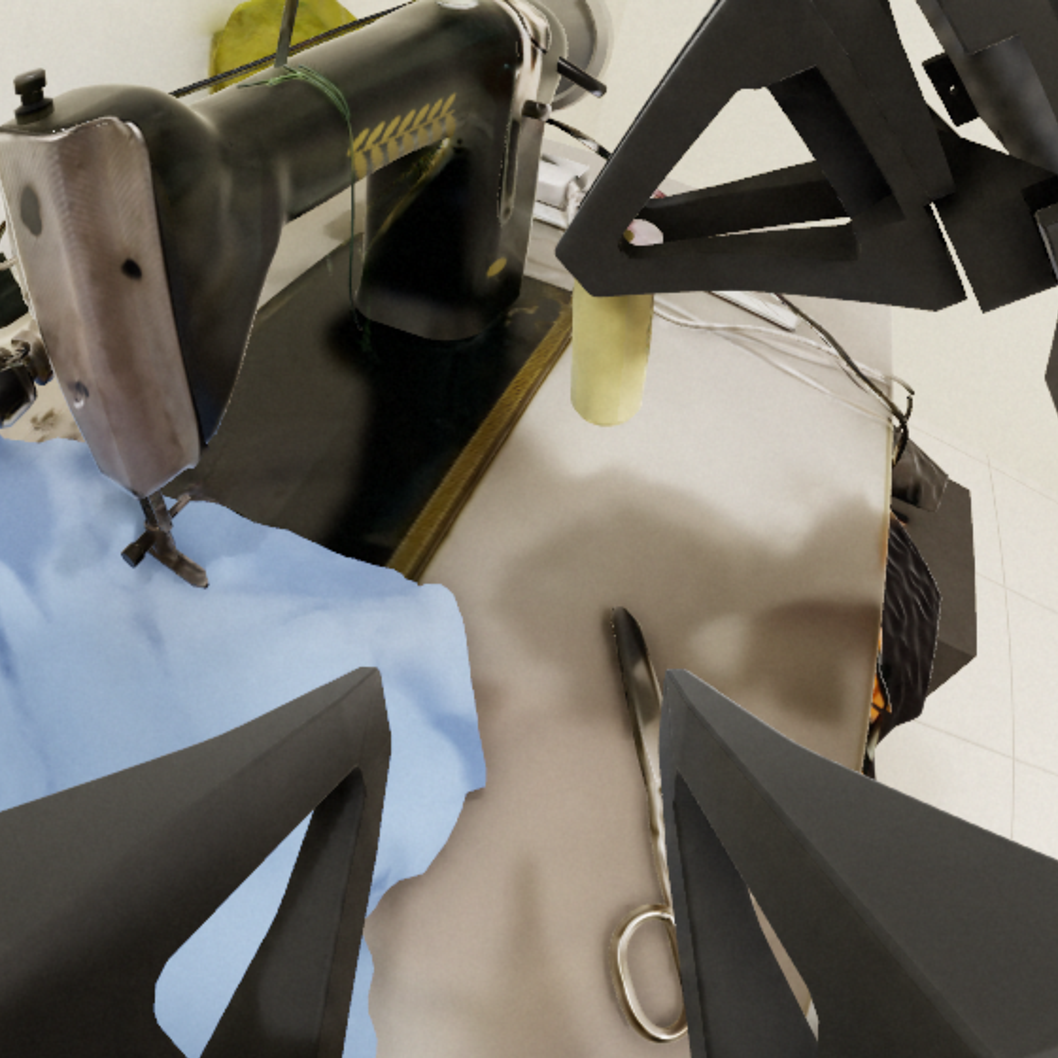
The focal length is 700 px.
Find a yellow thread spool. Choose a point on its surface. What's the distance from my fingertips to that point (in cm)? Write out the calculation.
Where the fingertips would meet: at (522, 707), depth ~ 9.6 cm
Yellow thread spool: at (605, 335), depth ~ 15.9 cm
Forward = object depth - fingertip depth = 15.9 - 9.6 = 6.3 cm
Right of the fingertips ~ 1.5 cm
Down from the fingertips ~ -7.1 cm
Total distance = sqrt(forward**2 + right**2 + down**2) = sqrt(6.3**2 + 1.5**2 + (-7.1)**2) = 9.6 cm
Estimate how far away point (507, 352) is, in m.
0.39
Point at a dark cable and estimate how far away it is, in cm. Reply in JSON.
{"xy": [809, 322], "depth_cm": 41.0}
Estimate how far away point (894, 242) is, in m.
0.10
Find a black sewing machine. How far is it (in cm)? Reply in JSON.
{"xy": [424, 324], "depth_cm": 38.8}
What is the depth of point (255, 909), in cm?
18.4
